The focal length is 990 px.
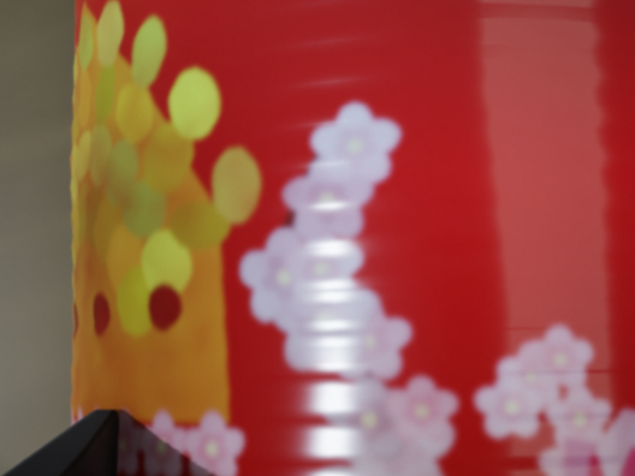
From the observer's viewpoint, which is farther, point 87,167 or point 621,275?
point 87,167

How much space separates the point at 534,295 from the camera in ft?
0.334

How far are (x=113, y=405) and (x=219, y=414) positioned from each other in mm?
19

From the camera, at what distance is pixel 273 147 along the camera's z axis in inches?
4.28

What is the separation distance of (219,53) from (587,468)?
0.060 m

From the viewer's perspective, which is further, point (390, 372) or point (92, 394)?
point (92, 394)

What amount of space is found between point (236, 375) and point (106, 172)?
3.5cm

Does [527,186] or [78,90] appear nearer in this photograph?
[527,186]

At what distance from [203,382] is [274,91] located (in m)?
0.033

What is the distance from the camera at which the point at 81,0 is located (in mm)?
141

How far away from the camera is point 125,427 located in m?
0.118

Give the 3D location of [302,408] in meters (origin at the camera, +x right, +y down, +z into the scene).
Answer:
(-0.002, 0.018, 0.104)

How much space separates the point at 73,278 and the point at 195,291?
3.6cm

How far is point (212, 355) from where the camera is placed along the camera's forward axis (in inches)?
4.32

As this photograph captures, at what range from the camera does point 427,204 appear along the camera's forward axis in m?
0.103

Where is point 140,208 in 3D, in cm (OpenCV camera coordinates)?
(-2.1, -0.4, 11.9)

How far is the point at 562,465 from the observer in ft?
0.329

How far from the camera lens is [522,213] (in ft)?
0.338

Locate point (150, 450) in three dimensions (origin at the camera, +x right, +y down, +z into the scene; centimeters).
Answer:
(-1.9, 2.4, 11.3)

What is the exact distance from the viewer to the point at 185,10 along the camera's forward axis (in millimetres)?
117
